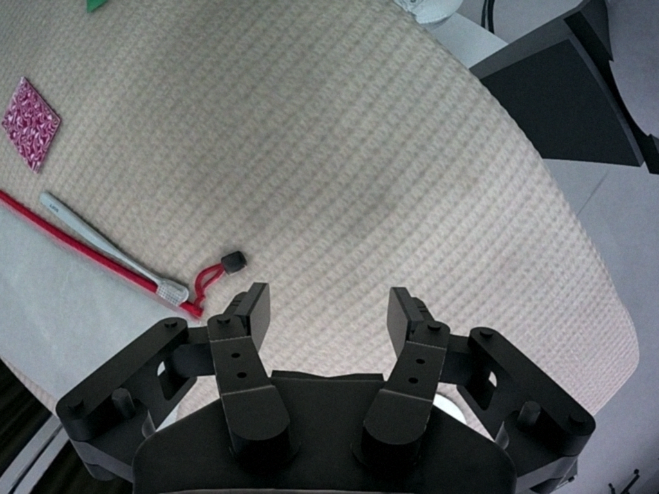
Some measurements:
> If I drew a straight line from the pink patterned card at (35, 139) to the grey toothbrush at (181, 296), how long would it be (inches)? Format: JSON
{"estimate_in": 8.1}
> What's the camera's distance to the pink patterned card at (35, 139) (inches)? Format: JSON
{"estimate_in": 7.9}
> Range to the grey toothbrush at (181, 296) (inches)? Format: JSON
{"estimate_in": 8.8}
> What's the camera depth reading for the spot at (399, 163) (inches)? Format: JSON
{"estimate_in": 8.4}
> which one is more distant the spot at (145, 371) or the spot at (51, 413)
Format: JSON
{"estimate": "spot at (51, 413)"}
